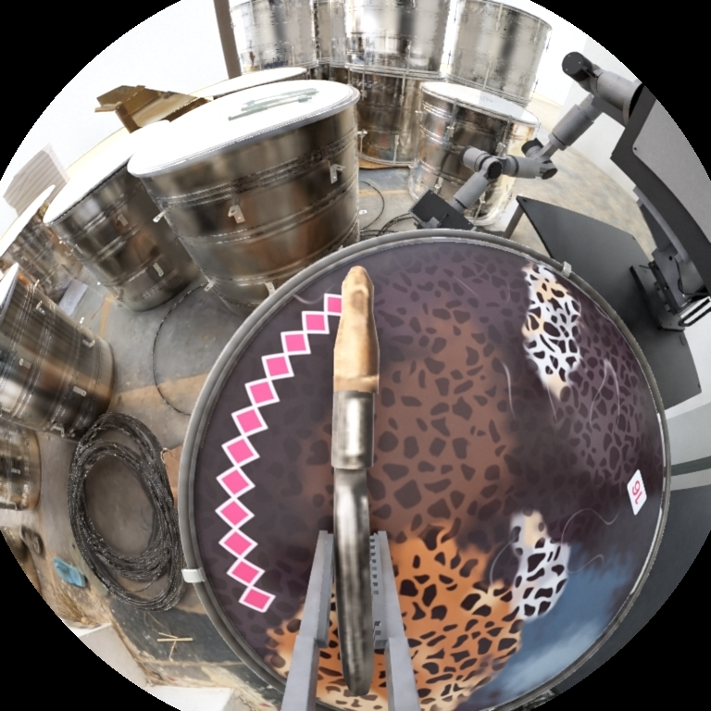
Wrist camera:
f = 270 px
The file at 362,386 lies at roughly 12.0 centimetres from the camera.
Comparing the big steel drum at 310,198 with pixel 585,478, the object at greater depth is the big steel drum at 310,198.
The distance between the camera and pixel 210,493 comes out to 13.1 centimetres.
Pixel 174,456 is at a depth of 53.3 centimetres.
